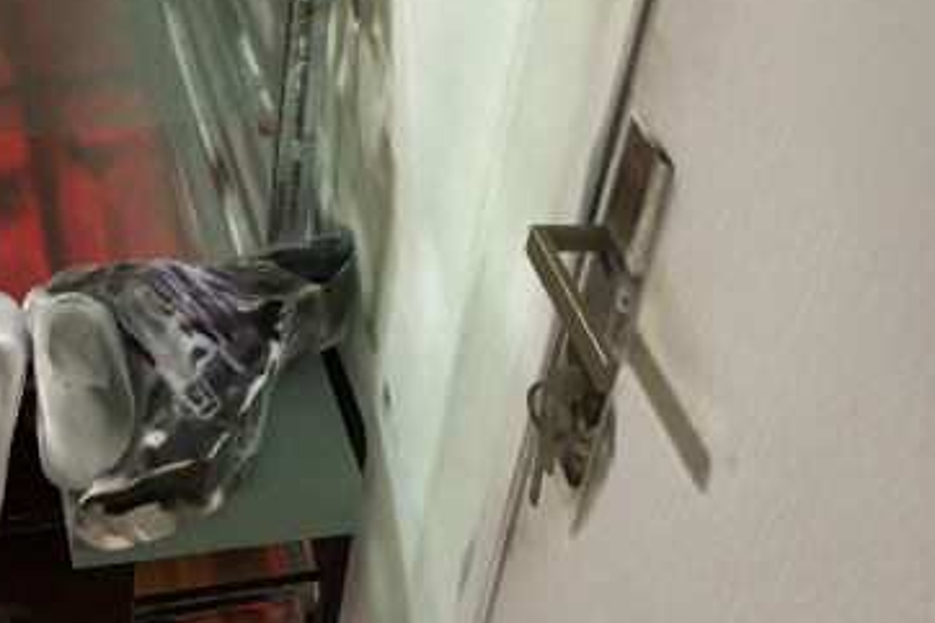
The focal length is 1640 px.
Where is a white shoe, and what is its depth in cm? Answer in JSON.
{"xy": [78, 443], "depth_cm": 153.5}
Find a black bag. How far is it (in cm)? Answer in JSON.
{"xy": [226, 363], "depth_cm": 160.4}
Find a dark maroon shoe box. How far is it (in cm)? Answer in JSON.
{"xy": [19, 613], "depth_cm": 169.2}
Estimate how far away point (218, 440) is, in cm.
152.6
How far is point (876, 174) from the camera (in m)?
0.791
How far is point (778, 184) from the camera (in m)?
0.881
